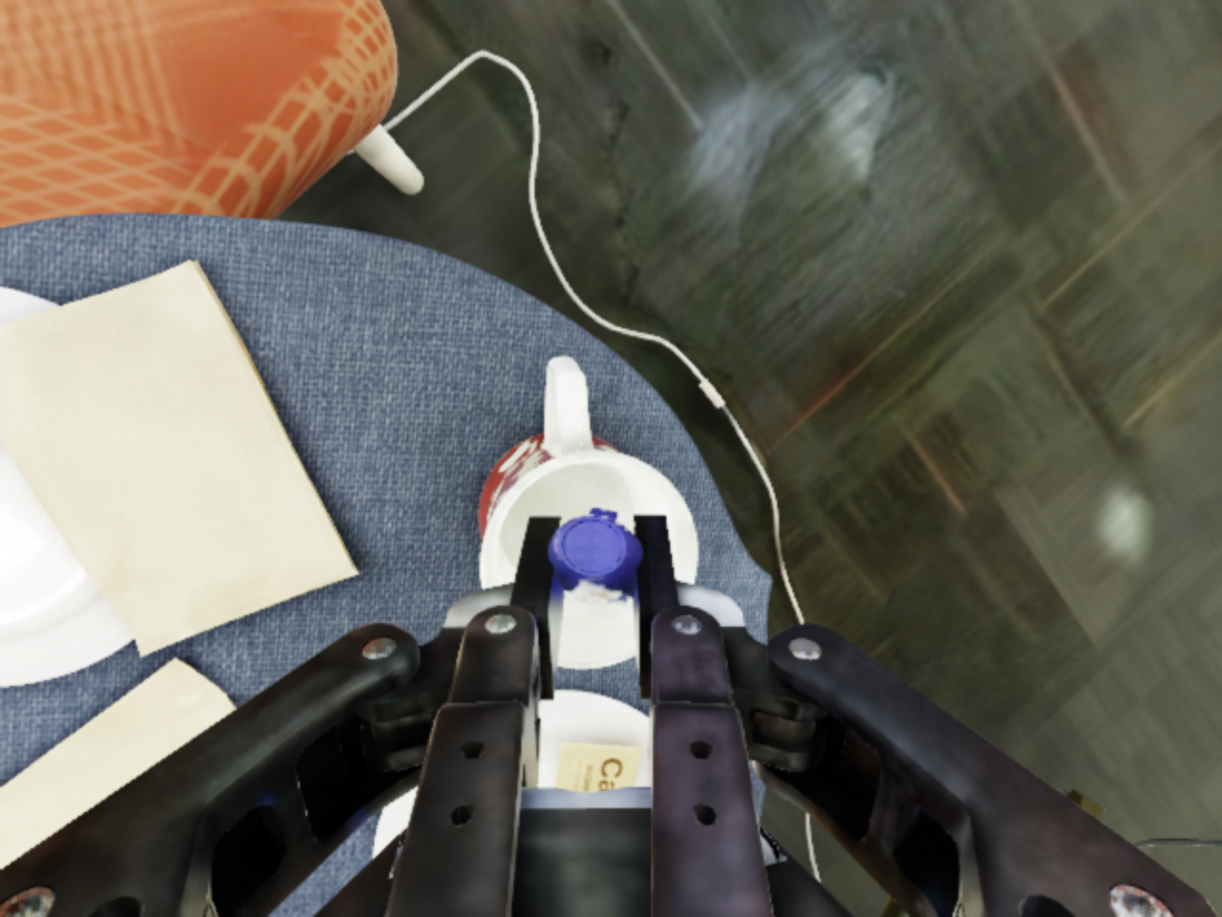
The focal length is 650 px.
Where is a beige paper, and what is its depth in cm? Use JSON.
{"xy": [188, 512], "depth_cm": 31.1}
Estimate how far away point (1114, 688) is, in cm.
138.4
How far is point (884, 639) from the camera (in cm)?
125.2
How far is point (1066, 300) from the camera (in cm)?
122.6
